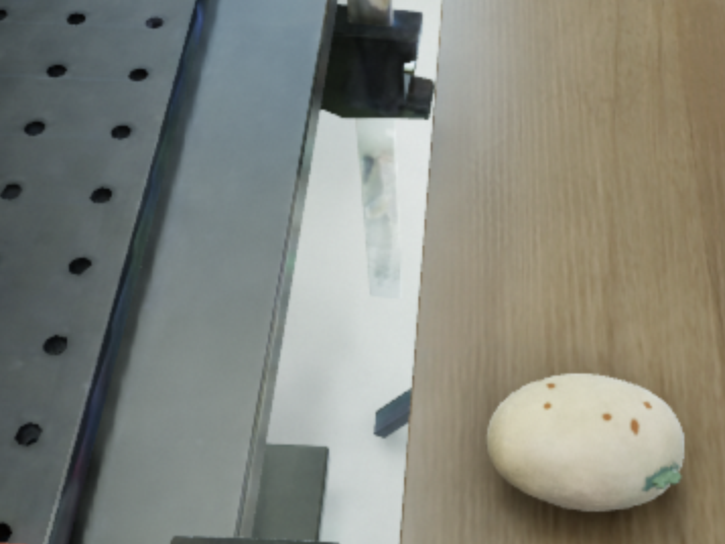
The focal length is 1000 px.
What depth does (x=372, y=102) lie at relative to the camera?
1.399 ft

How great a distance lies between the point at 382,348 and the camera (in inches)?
46.84

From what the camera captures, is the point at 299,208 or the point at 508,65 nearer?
the point at 299,208

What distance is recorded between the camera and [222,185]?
12.06 inches

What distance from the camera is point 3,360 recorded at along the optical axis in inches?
10.00

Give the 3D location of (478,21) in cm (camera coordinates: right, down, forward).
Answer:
(5.3, -11.4, 45.5)

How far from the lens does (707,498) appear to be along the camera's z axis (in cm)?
30.7

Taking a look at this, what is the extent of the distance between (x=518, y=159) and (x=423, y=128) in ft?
3.362

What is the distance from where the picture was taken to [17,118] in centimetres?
30.7

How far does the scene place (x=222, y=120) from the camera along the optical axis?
0.324 meters

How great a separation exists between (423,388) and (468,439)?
0.079 feet

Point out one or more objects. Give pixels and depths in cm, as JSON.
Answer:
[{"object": "plush potato", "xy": [553, 439], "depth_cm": 28.6}]

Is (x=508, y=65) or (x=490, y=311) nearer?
(x=490, y=311)

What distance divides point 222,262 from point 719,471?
17.0 centimetres

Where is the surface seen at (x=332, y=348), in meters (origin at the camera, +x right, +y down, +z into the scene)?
(-0.035, 0.090, 1.192)

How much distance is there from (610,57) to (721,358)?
0.160 metres

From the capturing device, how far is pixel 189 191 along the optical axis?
1.001 feet

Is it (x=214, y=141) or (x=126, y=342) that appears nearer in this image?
(x=126, y=342)
